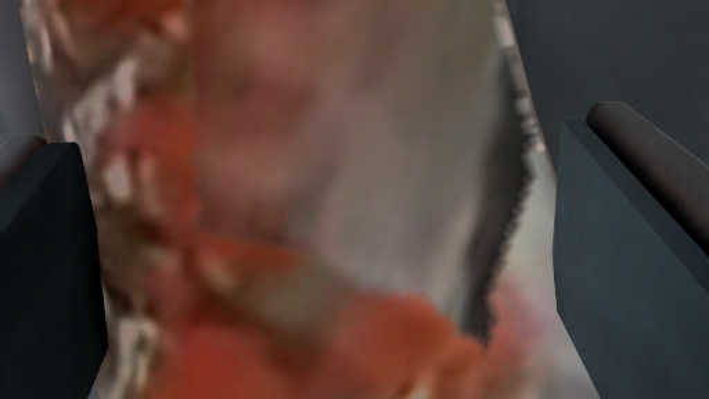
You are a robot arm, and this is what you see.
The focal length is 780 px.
Along the camera's viewing axis, the surface at <366, 380> is 77 mm out.
The surface at <85, 273> has a depth from the camera of 75 mm.
The z-distance from the camera to the surface at <150, 29> is 79 mm.
From the viewpoint of this photo, the surface at <550, 356> is 81 mm away.
The estimated depth of the surface at <168, 227> from the camera is 78 mm.
